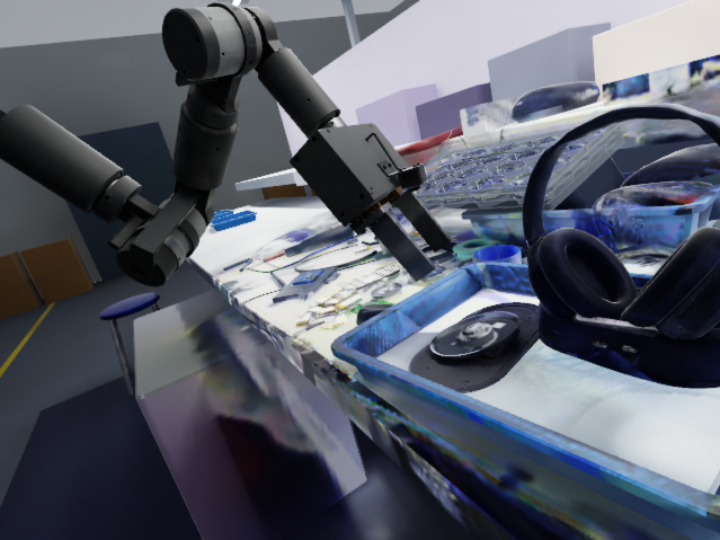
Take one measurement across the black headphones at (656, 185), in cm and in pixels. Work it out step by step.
Actual size ≈ 16.0 cm
Edge pixels: (631, 324), (671, 103)
Size in pixels = √((671 − 631)² + (324 − 103)²) = 225 px
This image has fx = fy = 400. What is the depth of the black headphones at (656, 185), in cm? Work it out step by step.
Distance = focal length × actual size / size in pixels = 400 × 16.0 / 225 = 28.4 cm
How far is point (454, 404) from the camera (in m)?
0.295
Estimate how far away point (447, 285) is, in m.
0.529
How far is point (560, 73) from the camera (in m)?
1.119
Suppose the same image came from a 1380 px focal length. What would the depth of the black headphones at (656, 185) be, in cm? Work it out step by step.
Distance = focal length × actual size / size in pixels = 1380 × 16.0 / 225 = 98.1 cm
